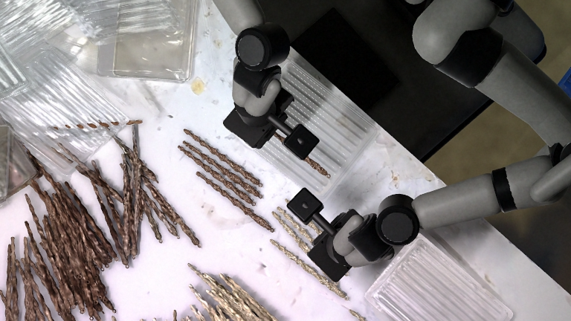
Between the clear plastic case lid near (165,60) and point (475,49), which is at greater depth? The clear plastic case lid near (165,60).
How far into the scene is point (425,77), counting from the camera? 322 centimetres.
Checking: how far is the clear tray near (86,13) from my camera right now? 267 centimetres.
